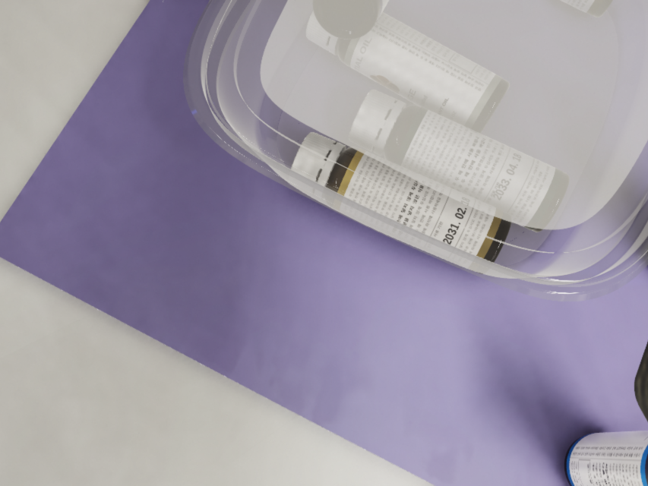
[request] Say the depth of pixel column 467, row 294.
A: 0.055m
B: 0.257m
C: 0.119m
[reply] B
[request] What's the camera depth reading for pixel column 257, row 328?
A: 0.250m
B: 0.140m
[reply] A
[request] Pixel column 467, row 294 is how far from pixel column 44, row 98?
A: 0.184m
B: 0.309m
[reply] A
